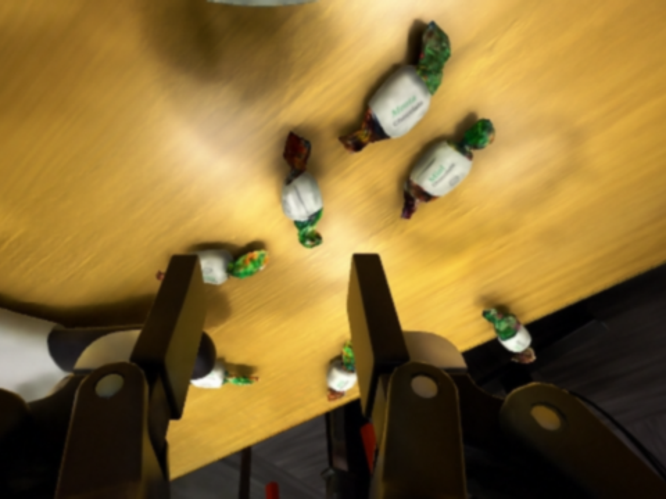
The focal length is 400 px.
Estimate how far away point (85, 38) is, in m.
0.162
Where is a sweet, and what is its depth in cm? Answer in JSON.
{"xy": [296, 208], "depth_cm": 18.8}
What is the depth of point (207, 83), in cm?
17.2
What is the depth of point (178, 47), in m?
0.164
